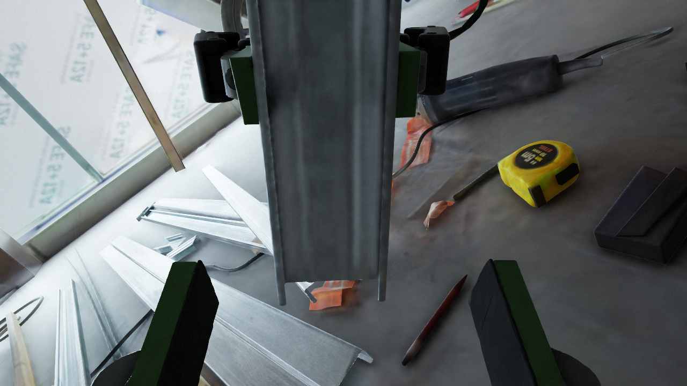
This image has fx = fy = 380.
what depth is the wooden batten at column 16, row 350 at
Give it in centimeters. Round it. Number only.
Answer:
94
How much is the distance from the red pencil at column 447, row 303 to the long silver metal profile at column 216, row 226? Give it in centimeters. Round it. Number only.
Answer:
69
What depth does the camera see the dark rectangular block at column 646, row 207 at? Give it in centimeters. Round it. Number only.
Answer:
29
How far is the red pencil at column 447, row 303 from where the picture was taken? Give it in centimeters. Round it. Number only.
Answer:
35
Does the dark grey angle grinder at column 475, row 97 appear deeper in the image than the yellow tape measure at column 530, row 165?
Answer:
Yes
Estimate the distance between the camera and the long silver metal profile at column 216, row 226. Give it in centimeters. Round it. Number only.
Answer:
91
How far is the point at column 517, row 374 from me, looking through this camera? Give it in centimeters. Round it. Number only.
Answer:
10
